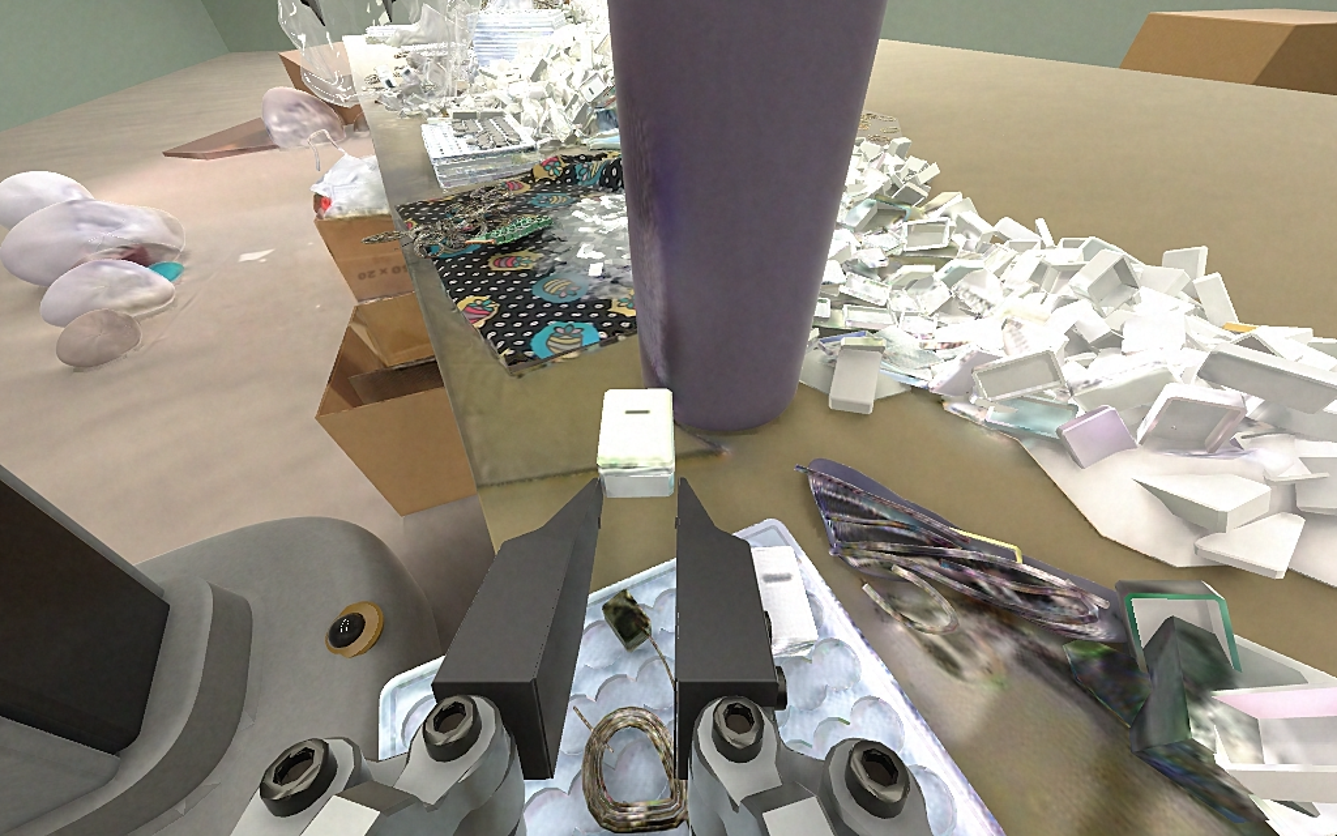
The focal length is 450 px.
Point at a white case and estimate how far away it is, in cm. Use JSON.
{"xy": [646, 436], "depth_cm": 10.9}
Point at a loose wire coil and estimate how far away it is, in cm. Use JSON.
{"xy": [652, 724], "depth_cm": 10.9}
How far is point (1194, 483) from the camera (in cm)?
14.5
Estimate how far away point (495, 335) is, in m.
0.240
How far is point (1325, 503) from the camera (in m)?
0.135
